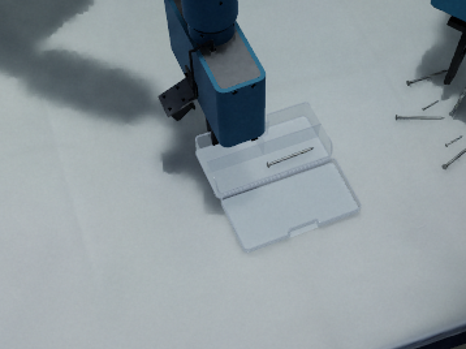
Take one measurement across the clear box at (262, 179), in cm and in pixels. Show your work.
Real size ≈ 13.5 cm
Edges: (216, 197), (331, 153)
Size in pixels = √((331 − 216)² + (197 − 153)²) = 123 px
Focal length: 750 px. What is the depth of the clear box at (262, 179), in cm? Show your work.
Distance from the camera = focal length × real size ÷ size in pixels = 750 × 13.5 ÷ 123 = 82.3 cm
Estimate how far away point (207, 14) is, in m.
0.61
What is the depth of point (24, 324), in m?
0.70
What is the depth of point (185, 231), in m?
0.76
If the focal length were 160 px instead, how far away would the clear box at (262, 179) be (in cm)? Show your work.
Distance from the camera = focal length × real size ÷ size in pixels = 160 × 13.5 ÷ 123 = 17.6 cm
